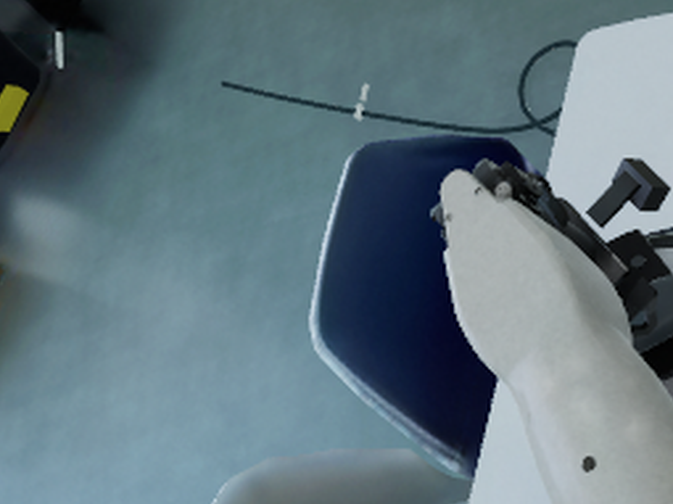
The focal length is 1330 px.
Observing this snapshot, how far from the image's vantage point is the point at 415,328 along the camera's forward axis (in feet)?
6.68

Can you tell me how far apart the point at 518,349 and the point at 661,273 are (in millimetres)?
421

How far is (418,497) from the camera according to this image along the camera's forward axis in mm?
1874

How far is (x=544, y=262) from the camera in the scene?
904 millimetres

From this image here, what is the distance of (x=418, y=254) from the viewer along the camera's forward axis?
80.11 inches

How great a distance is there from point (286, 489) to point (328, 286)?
0.30 metres

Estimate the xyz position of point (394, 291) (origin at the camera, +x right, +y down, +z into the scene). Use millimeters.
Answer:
(87, 59, 2001)

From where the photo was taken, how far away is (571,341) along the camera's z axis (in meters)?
0.87

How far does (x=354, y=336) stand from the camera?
1903 millimetres

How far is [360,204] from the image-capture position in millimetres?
1921

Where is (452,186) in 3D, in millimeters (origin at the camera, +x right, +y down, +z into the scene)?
(87, -49, 993)

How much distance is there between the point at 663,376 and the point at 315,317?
71.7 cm

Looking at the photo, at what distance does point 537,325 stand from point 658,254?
436mm

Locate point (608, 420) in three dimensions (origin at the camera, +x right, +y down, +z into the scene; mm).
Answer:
(170, 106, 817)

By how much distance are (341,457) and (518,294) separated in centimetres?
87.7

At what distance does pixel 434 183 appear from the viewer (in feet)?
6.55

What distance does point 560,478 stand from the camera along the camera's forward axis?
82.4 cm
